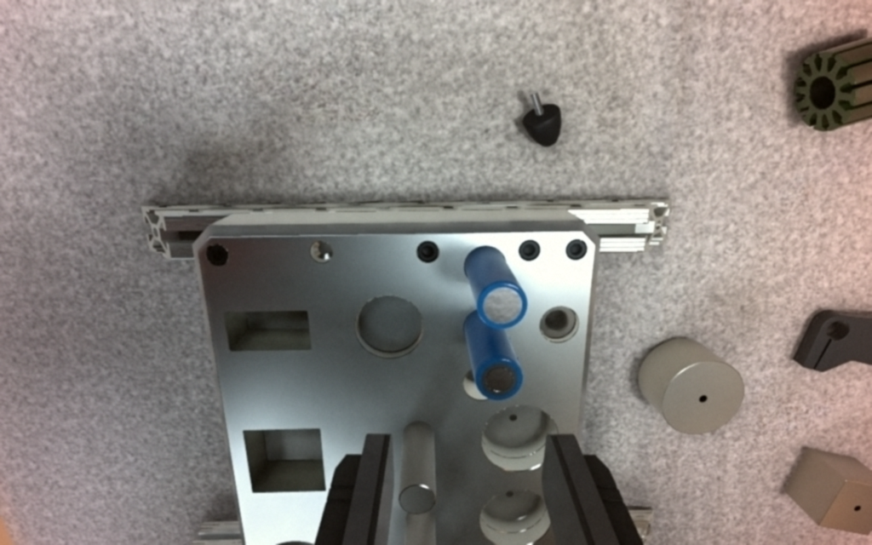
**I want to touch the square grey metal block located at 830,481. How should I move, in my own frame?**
24.4 centimeters right, then 14.2 centimeters down, then 13.0 centimeters forward

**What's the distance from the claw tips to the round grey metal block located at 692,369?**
approx. 19.6 centimeters

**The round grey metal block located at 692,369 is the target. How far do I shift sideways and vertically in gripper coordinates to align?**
13.7 centimeters right, then 5.6 centimeters down

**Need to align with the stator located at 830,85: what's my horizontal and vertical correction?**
19.5 centimeters right, then 9.3 centimeters up

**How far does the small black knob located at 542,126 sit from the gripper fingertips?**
approx. 17.4 centimeters

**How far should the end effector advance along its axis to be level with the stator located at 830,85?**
approx. 16.6 centimeters

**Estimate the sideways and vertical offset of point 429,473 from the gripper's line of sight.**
1.2 centimeters left, then 5.8 centimeters down

